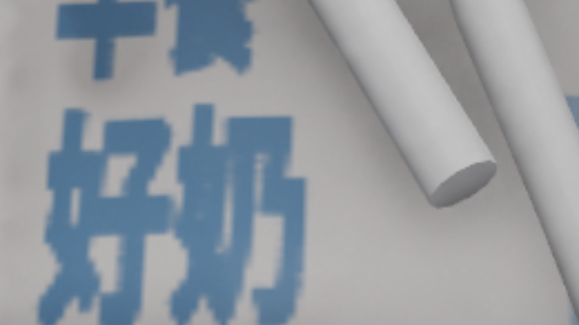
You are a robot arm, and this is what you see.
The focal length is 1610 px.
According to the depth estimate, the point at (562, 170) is 3 inches from the camera.
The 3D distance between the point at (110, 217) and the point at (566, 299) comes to 1 inch.
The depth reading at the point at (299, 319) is 3 inches.
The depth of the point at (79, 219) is 4 inches.
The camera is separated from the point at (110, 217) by 4 inches.
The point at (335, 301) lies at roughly 3 inches from the camera.
